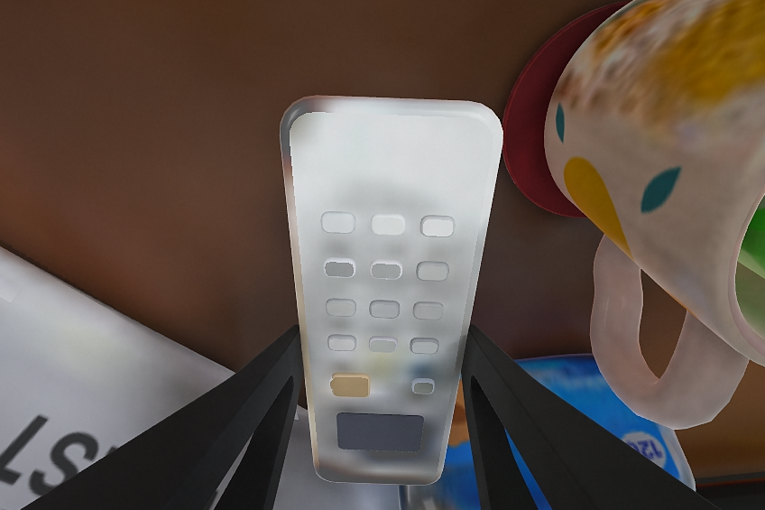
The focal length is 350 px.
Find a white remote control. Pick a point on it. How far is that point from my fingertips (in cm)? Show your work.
Where the fingertips would meet: pixel (383, 339), depth ≈ 11.3 cm
White remote control: pixel (391, 363), depth ≈ 10.7 cm
Forward = object depth − fingertip depth = 10.7 − 11.3 = -0.6 cm
Right of the fingertips ≈ 0.3 cm
Down from the fingertips ≈ 0.6 cm
Straight-line distance = √(forward² + right² + down²) = √((-0.6)² + 0.3² + 0.6²) = 0.9 cm
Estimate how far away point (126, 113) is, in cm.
15.9
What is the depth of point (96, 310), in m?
0.19
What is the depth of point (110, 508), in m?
0.04
